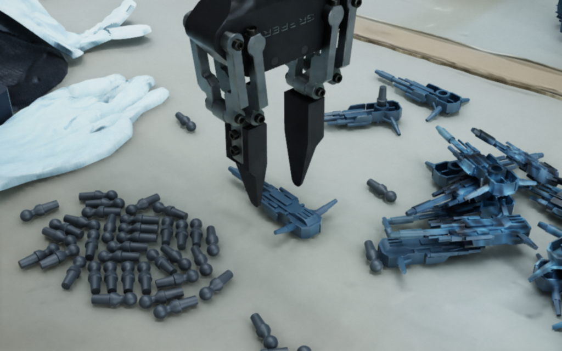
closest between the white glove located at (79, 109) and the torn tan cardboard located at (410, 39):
the white glove
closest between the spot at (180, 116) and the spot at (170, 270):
the spot at (170, 270)
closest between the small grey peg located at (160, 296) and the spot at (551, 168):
the small grey peg located at (160, 296)
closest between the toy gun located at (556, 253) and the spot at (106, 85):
the toy gun located at (556, 253)
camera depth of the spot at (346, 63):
41.9 centimeters
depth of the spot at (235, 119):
39.1 centimeters
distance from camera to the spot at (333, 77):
42.6 centimeters
